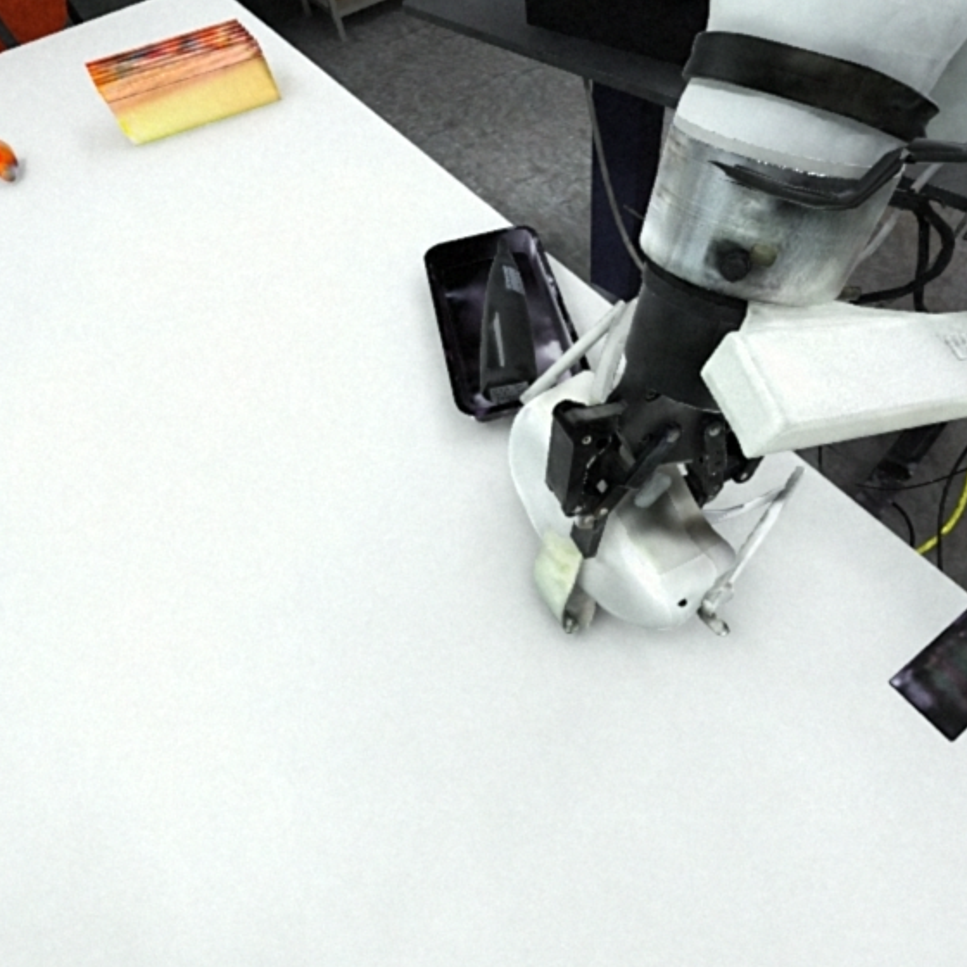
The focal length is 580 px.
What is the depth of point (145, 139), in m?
0.822
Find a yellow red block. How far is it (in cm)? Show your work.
Position in the image: (242, 90)
Edges: (121, 124), (273, 77)
Size in the image = sqrt((273 - 121)^2 + (124 - 77)^2) = 159 px
Real size: about 21.7 cm
Distance = focal length * real size / size in the image = 580 * 21.7 / 159 = 79.2 cm
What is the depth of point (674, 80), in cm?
81.2
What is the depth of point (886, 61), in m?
0.176
